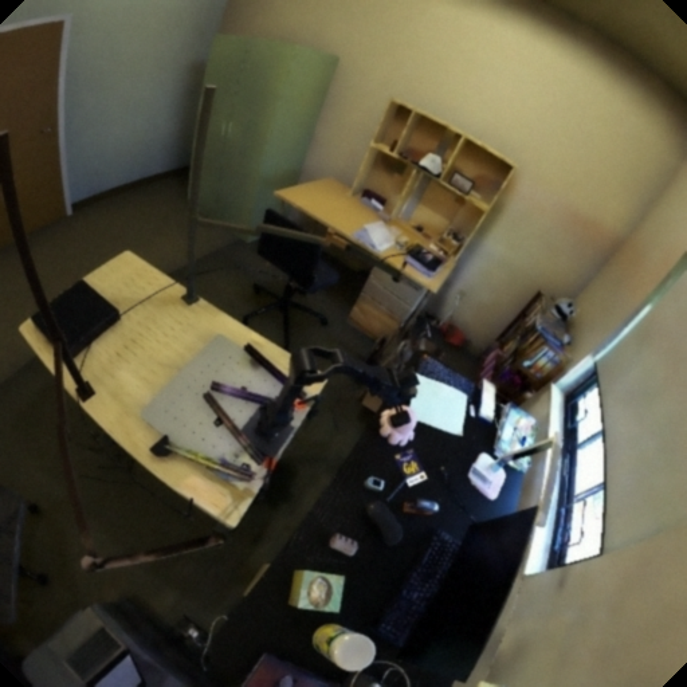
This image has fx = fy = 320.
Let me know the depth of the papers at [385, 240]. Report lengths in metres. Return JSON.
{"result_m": 2.17}
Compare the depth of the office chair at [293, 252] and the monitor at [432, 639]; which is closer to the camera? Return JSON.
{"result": "monitor"}
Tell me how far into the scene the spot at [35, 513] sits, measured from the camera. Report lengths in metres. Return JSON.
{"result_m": 0.95}
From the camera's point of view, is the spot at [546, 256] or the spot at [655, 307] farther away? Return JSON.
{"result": "spot at [546, 256]"}
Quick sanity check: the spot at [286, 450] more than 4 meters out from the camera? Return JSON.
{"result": false}
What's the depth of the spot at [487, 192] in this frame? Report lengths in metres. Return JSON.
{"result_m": 2.07}
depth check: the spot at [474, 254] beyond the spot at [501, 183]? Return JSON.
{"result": true}
